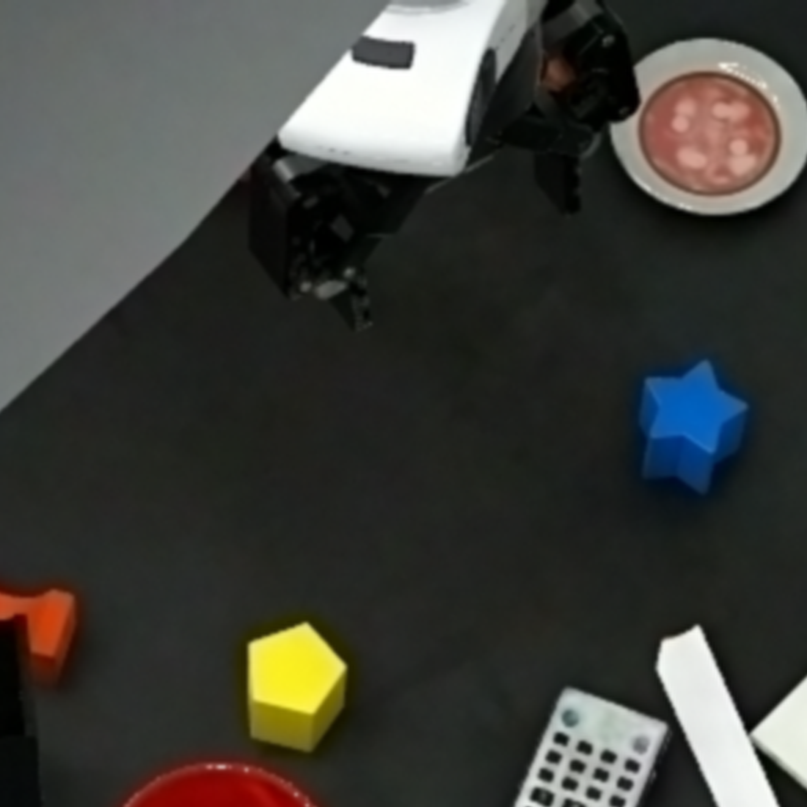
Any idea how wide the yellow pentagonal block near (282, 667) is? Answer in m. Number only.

0.04

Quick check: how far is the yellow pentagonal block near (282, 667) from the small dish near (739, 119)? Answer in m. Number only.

0.35

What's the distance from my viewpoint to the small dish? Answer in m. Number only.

2.34

